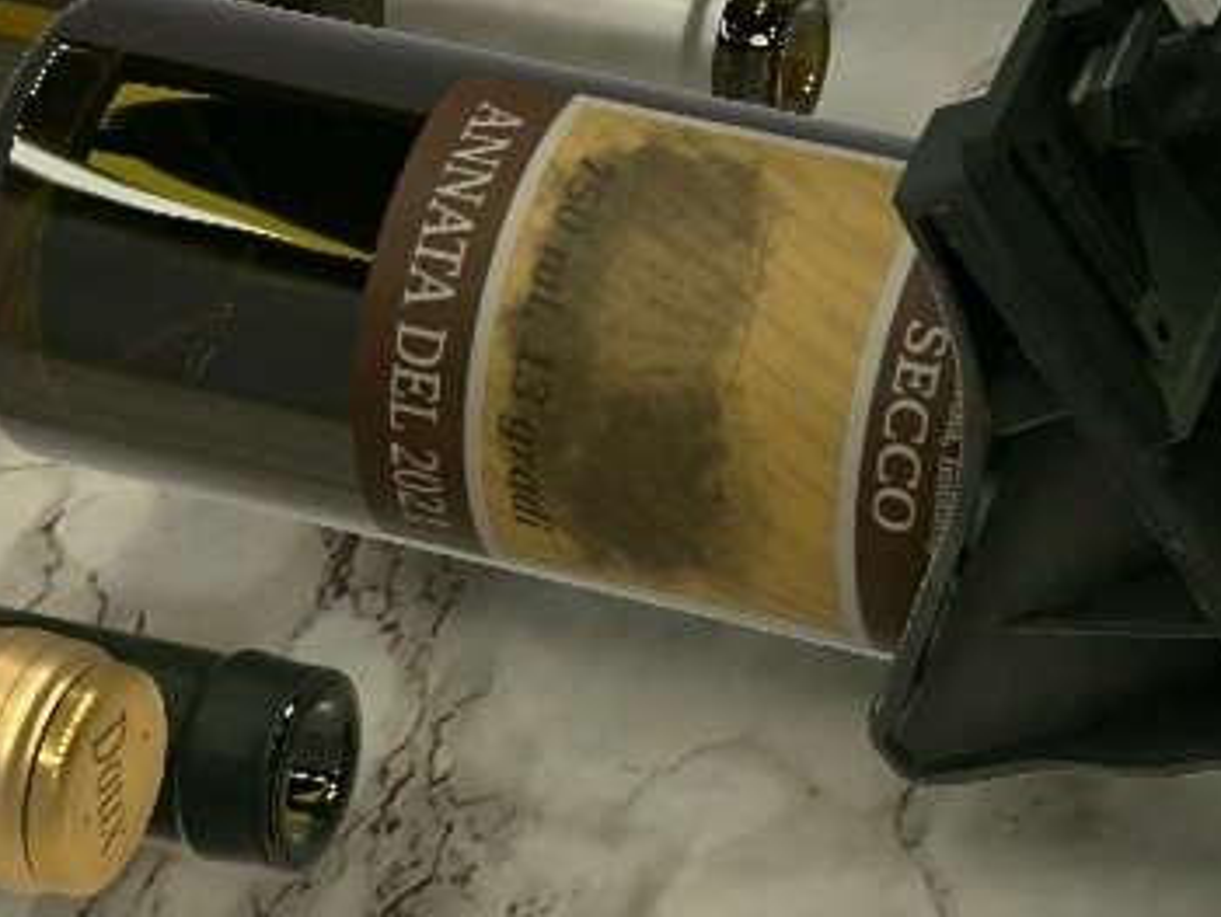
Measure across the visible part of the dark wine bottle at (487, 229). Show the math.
Real size ≈ 7.3 cm
Opposite edges: (413, 546), (528, 59)
Size in the image = √((528 - 413)² + (546 - 59)²) = 500 px
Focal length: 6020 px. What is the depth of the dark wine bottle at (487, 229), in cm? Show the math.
Distance from the camera = focal length × real size / size in the image = 6020 × 7.3 / 500 = 87.9 cm
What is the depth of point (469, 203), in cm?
85.9
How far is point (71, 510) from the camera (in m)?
0.959
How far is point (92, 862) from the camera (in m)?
0.702
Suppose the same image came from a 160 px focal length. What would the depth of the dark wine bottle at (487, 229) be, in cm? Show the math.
Distance from the camera = focal length × real size / size in the image = 160 × 7.3 / 500 = 2.3 cm
